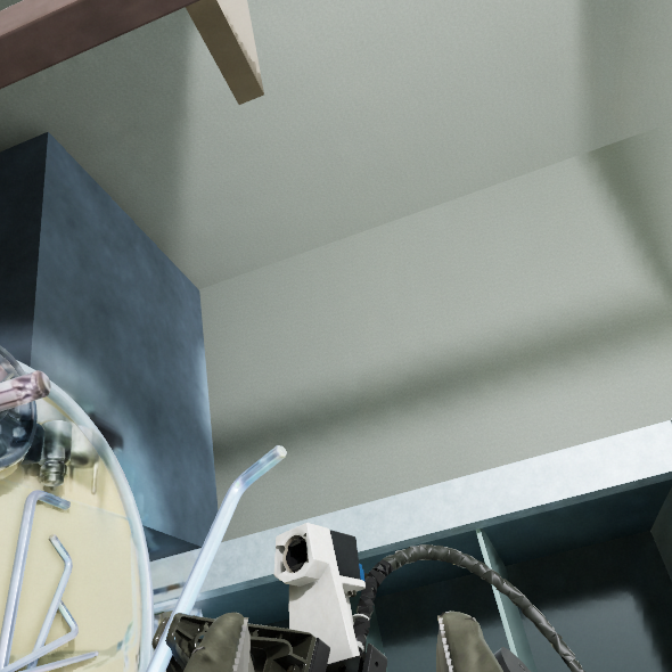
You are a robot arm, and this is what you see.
### Need depth of point <649, 378> from the camera. Use m. Number only.
1.34

### What is the depth value of the chuck @ <54, 461> in m? Number only.
0.59

### Say the depth of the hex key @ <186, 598>. Use m. Number only.
0.32

